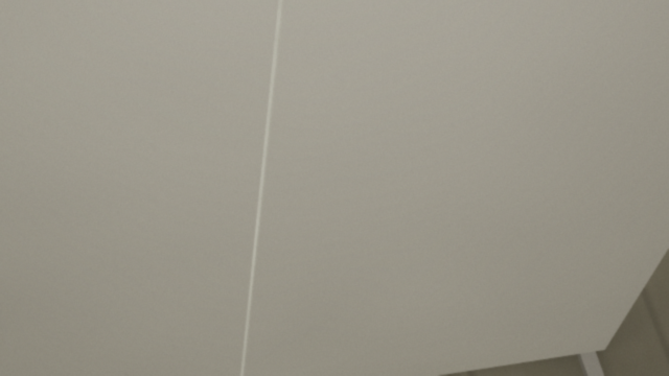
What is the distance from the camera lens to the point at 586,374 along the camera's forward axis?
3013 mm

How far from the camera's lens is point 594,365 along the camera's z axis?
3027mm

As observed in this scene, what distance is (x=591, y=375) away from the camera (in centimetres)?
301.0

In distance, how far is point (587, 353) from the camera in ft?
9.981
